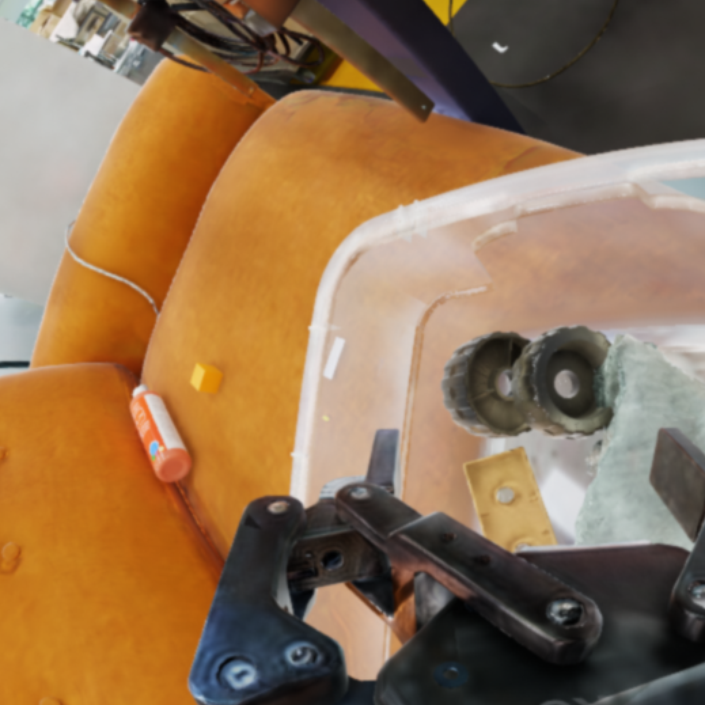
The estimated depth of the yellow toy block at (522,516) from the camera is 26 cm.
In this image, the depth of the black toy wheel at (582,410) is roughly 25 cm.
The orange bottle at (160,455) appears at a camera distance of 56 cm.
